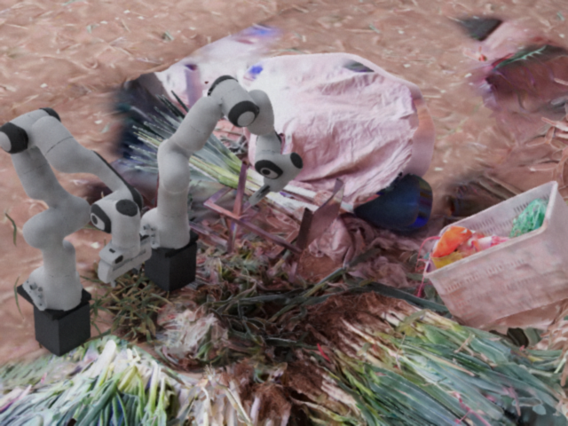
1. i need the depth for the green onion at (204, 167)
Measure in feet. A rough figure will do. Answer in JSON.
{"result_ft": 15}
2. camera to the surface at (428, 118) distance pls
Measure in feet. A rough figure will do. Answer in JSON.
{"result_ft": 16}
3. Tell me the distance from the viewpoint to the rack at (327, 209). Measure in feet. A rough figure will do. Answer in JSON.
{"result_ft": 15}
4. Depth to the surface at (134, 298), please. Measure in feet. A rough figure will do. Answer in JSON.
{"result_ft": 14}
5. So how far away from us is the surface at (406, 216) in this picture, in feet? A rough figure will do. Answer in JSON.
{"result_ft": 16}
